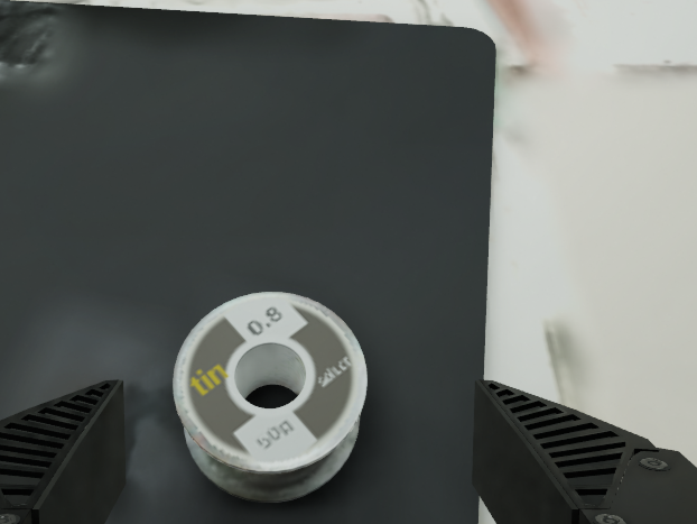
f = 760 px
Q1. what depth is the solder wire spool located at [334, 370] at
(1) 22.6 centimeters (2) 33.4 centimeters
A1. (1) 22.6 centimeters

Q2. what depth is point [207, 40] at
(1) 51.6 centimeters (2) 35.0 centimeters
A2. (2) 35.0 centimeters

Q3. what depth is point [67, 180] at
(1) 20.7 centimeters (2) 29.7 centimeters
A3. (2) 29.7 centimeters

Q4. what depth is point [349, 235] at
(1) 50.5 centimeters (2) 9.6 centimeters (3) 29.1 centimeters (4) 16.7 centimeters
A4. (3) 29.1 centimeters

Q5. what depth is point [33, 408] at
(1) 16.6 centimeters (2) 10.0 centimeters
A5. (1) 16.6 centimeters

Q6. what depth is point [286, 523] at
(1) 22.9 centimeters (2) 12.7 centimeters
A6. (1) 22.9 centimeters

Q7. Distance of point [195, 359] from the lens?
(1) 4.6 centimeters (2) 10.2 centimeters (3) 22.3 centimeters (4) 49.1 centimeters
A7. (3) 22.3 centimeters

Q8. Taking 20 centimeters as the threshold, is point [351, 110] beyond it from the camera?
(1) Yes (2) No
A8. (1) Yes

